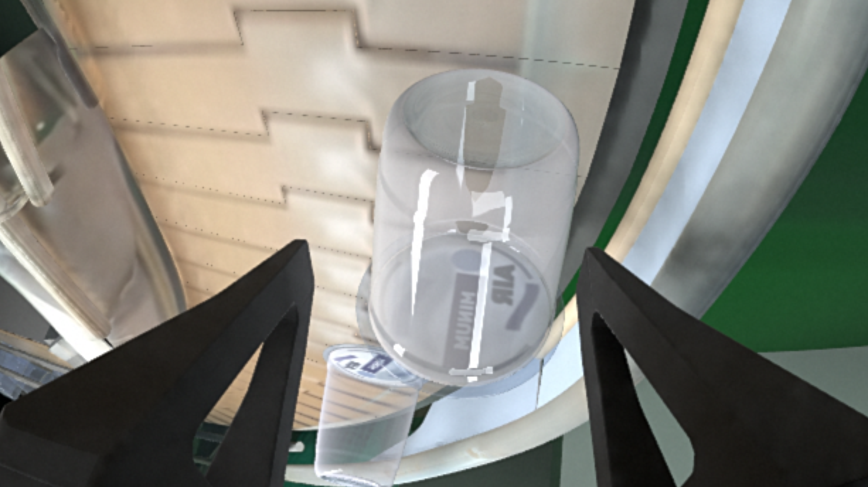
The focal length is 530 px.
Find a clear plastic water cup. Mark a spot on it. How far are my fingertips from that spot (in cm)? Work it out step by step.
Where the fingertips would meet: pixel (446, 265), depth ≈ 11.7 cm
Clear plastic water cup: pixel (490, 160), depth ≈ 10.8 cm
Forward = object depth - fingertip depth = 10.8 - 11.7 = -0.9 cm
Right of the fingertips ≈ 0.9 cm
Down from the fingertips ≈ -2.3 cm
Distance = sqrt(forward^2 + right^2 + down^2) = sqrt((-0.9)^2 + 0.9^2 + (-2.3)^2) = 2.6 cm
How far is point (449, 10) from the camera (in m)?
0.124
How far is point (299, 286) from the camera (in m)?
0.106
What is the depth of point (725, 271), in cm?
10.5
